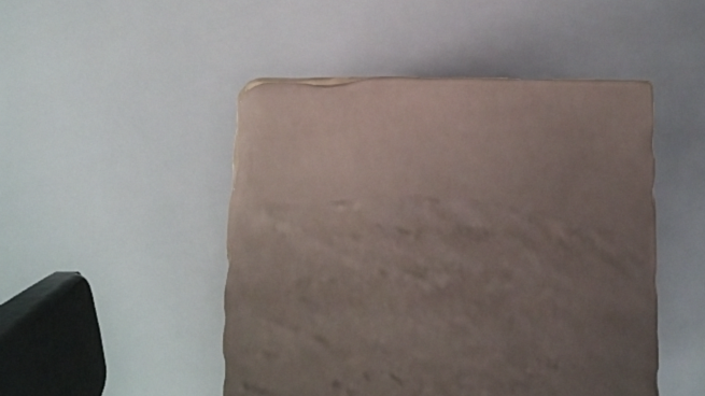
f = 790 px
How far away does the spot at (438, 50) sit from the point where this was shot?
Roughly 171 millimetres.
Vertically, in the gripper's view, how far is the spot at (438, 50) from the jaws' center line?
29 millimetres up.
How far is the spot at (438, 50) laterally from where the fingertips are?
5 millimetres right.
